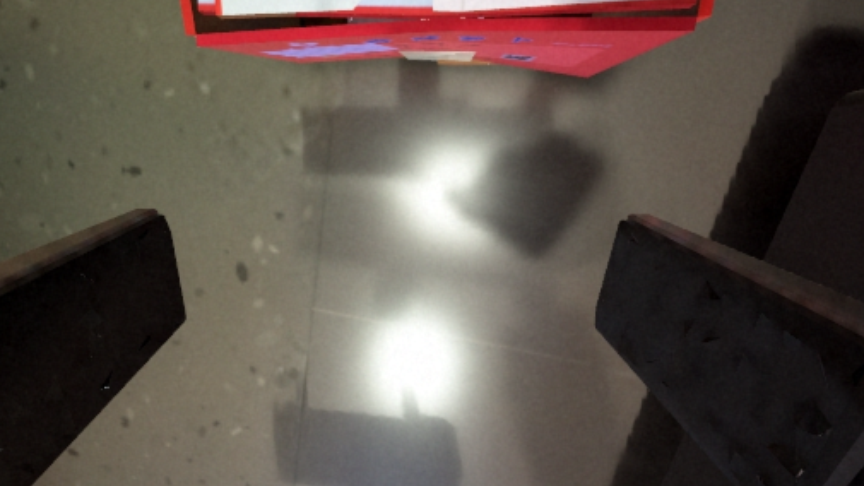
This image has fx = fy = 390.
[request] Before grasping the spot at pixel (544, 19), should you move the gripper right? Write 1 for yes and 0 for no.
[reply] 1
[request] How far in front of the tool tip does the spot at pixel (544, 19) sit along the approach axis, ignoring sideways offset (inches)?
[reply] ~5 inches
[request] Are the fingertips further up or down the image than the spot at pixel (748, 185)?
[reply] down
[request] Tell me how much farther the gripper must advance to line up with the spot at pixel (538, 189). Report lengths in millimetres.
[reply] ~227 millimetres
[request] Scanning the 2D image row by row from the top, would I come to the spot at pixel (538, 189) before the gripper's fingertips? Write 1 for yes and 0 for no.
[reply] 1
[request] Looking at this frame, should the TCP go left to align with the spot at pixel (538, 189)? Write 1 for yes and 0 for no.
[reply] 0
